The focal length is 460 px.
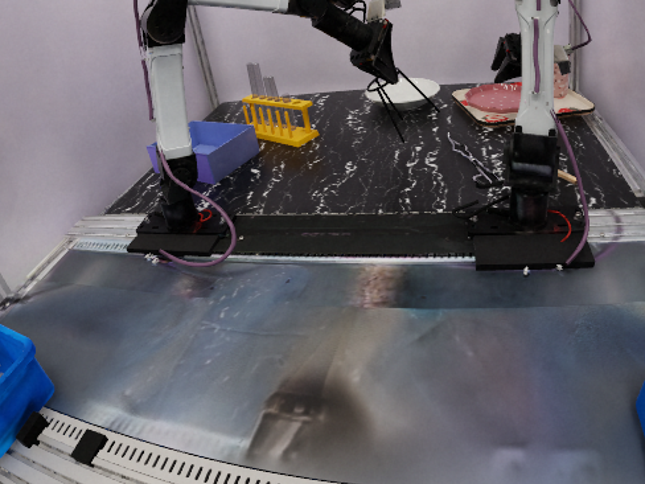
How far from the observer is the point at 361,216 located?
79.4 centimetres

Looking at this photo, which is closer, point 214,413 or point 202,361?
point 214,413

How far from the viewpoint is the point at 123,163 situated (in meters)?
1.101

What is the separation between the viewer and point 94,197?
3.287ft

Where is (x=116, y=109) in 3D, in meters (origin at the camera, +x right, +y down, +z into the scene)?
(-0.529, -0.336, 1.057)

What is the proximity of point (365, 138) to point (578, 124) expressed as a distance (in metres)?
0.528

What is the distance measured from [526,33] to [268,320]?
53.6 cm

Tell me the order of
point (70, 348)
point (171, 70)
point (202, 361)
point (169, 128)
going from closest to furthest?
1. point (202, 361)
2. point (70, 348)
3. point (171, 70)
4. point (169, 128)

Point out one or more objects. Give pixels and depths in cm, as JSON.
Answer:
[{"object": "cream strawberry tray", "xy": [494, 121], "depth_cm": 103.0}, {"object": "yellow test tube rack", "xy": [299, 138], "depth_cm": 109.1}]

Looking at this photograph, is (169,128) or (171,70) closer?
(171,70)

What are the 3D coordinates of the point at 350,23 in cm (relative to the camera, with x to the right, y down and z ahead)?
(5.8, -40.1, 77.4)

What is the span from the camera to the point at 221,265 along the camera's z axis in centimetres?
74.0

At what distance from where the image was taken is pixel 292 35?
1353 mm

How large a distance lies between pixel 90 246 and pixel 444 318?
69.2 centimetres

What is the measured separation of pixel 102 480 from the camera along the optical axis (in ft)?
1.403

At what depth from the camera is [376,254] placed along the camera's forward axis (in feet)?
2.308

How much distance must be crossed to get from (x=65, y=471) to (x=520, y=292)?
2.024ft

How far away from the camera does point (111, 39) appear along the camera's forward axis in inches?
39.50
